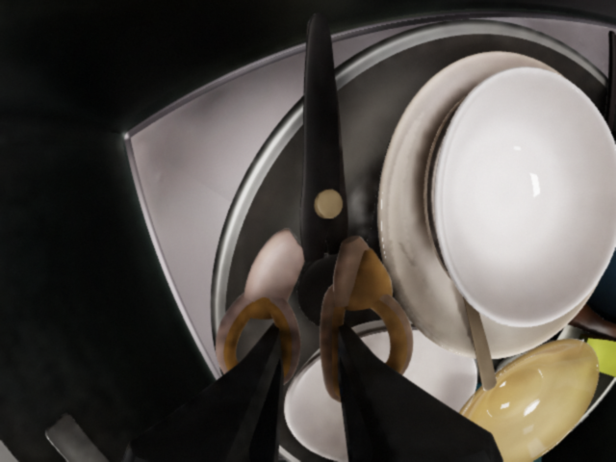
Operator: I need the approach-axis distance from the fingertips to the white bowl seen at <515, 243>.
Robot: ~1.2 inches
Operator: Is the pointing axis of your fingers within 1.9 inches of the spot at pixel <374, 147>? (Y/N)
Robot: N
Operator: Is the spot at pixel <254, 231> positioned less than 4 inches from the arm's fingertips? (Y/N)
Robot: Y
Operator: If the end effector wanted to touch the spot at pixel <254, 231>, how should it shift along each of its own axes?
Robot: 0.9 inches left, 1.3 inches up, 1.0 inches forward
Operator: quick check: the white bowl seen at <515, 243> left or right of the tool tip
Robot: right
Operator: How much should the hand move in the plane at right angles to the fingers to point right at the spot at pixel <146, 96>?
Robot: 4.3 inches left, 4.1 inches up
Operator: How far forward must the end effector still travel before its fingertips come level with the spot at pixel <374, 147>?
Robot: ~2.7 inches
